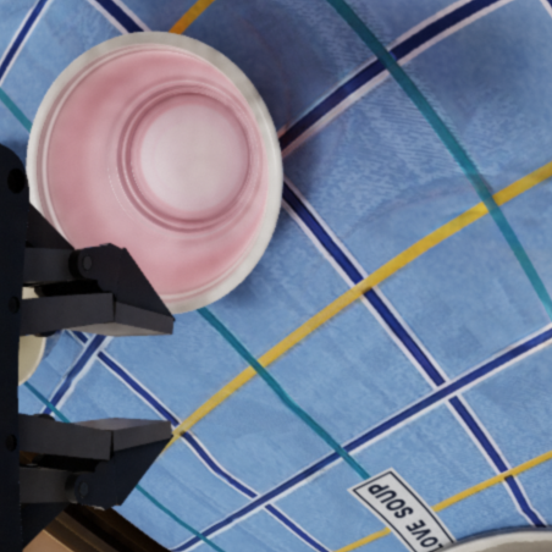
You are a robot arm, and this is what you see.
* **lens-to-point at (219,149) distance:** 22 cm
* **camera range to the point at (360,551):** 31 cm
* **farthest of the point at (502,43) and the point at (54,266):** The point at (502,43)
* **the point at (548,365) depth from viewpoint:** 22 cm
